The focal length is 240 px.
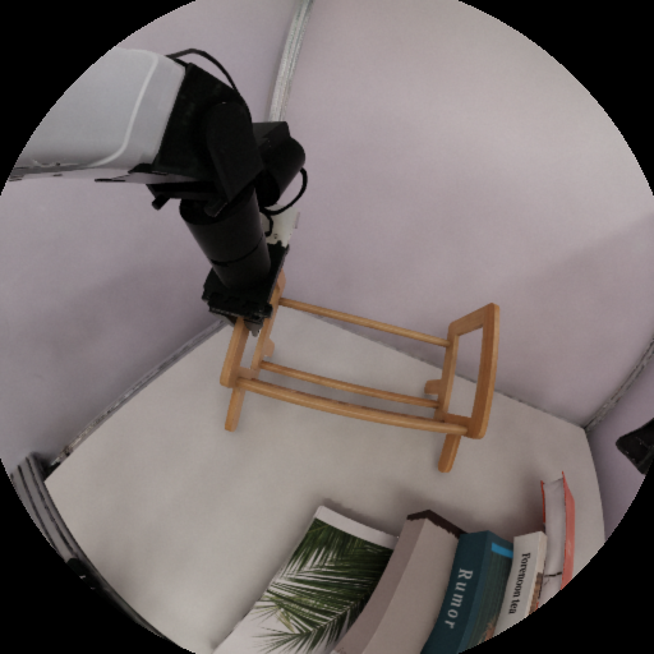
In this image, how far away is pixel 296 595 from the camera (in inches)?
5.55

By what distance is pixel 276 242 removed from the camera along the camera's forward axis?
0.836 feet

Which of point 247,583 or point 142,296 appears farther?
point 142,296

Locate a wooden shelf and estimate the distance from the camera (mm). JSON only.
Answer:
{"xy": [236, 376], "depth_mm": 292}

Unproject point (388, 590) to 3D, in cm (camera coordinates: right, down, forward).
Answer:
(5.9, 25.1, 12.6)

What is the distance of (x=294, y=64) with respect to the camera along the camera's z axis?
0.33m

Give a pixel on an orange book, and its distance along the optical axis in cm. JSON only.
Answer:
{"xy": [547, 491], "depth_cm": 21.2}

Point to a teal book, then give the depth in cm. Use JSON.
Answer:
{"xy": [473, 553], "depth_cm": 14.8}

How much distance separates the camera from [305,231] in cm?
56.7

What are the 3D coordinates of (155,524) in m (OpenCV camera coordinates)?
(-0.227, 0.260, 0.185)

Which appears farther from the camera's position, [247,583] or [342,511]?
[342,511]

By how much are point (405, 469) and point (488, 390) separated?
18.2cm

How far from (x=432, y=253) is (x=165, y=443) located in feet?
2.00

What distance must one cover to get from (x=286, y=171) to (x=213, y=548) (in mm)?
420

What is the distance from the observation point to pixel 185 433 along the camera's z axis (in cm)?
31.3

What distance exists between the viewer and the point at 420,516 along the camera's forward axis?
19.7cm

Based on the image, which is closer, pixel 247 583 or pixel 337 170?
pixel 247 583

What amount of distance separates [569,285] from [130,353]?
94.7 centimetres

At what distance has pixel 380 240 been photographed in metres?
0.50

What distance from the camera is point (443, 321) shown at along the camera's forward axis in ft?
1.73
